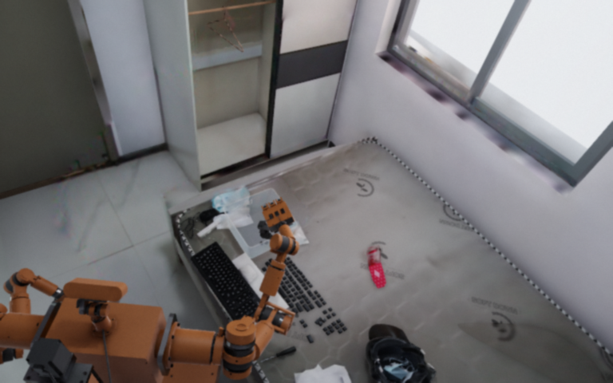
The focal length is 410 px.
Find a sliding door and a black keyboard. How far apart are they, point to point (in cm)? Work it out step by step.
Sliding door: pixel (310, 36), depth ≈ 252.8 cm
Black keyboard: pixel (242, 297), depth ≈ 179.5 cm
Difference across the image ≈ 146.4 cm
Depth difference = 252.8 − 179.5 = 73.3 cm
Total distance = √(difference across the image² + depth difference²) = √(146.4² + 73.3²) = 163.7 cm
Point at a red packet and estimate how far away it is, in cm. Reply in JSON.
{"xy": [373, 250], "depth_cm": 219.8}
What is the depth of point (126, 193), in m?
2.834
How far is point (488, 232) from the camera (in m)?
2.352
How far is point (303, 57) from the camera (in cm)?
262.0
